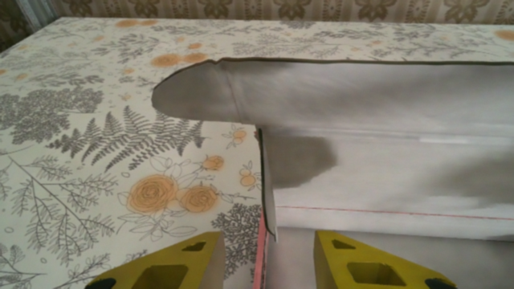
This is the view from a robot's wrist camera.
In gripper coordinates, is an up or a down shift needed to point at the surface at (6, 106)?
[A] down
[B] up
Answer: [A]
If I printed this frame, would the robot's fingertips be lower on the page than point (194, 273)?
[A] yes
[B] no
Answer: [B]
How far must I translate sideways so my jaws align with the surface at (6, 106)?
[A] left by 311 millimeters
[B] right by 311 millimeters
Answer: [A]
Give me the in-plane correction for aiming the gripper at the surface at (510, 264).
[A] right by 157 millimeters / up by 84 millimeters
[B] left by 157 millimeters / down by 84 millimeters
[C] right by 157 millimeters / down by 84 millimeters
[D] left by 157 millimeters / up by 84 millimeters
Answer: [C]
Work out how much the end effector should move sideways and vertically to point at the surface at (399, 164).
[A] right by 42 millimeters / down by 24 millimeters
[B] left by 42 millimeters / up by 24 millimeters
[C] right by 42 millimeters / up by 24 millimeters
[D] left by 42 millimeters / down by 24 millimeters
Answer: [C]
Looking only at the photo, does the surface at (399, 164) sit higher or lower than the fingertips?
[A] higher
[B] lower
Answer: [A]
